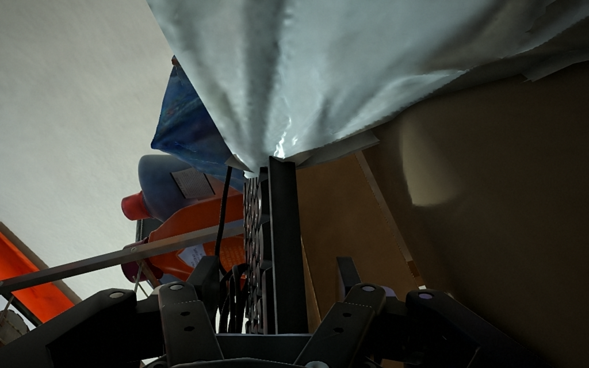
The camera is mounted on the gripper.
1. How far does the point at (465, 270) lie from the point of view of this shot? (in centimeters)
13.4
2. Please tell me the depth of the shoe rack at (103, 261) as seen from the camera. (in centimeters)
56.8
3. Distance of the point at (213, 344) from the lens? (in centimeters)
9.8
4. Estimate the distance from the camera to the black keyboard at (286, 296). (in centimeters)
18.1
